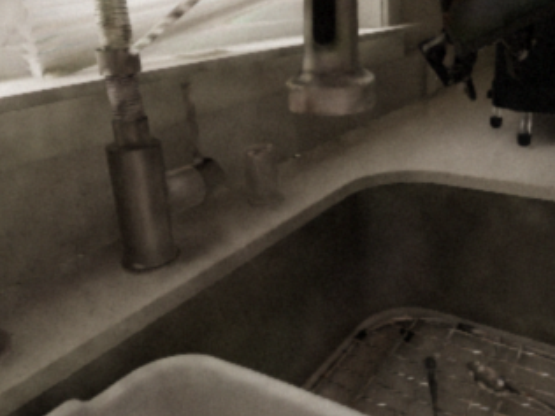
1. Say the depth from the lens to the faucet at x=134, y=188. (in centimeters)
44.0 cm or so.
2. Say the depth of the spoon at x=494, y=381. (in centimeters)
58.6 cm or so.
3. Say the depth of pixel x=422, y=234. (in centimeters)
69.5 cm or so.
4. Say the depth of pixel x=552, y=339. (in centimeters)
63.2 cm or so.
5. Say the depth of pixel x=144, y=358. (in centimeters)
43.3 cm or so.
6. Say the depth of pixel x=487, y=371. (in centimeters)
59.3 cm or so.
